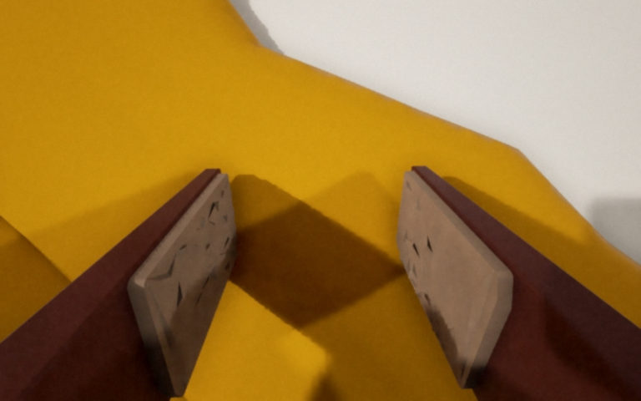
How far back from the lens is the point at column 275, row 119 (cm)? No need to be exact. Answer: 8 cm
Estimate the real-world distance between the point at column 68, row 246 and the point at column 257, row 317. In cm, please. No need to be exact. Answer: 5 cm
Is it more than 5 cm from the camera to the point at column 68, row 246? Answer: yes
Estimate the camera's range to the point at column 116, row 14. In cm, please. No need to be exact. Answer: 8 cm
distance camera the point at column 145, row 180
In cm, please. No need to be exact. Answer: 7 cm
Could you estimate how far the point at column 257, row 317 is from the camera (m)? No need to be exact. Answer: 0.07 m
